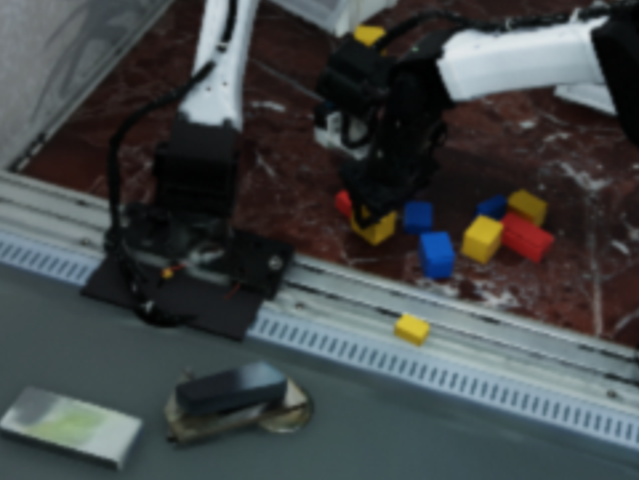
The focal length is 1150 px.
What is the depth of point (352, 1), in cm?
161.5
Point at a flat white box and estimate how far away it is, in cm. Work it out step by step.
Pixel: (30, 425)
Opposite edges: (8, 410), (135, 447)
Apparent size = √((135 − 8)² + (447 − 410)²) = 132 px
Physical size ≈ 12.4 cm
Depth = focal length × physical size ÷ apparent size = 1150 × 12.4 ÷ 132 = 108.0 cm
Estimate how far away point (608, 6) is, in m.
1.022
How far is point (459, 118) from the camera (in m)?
1.530
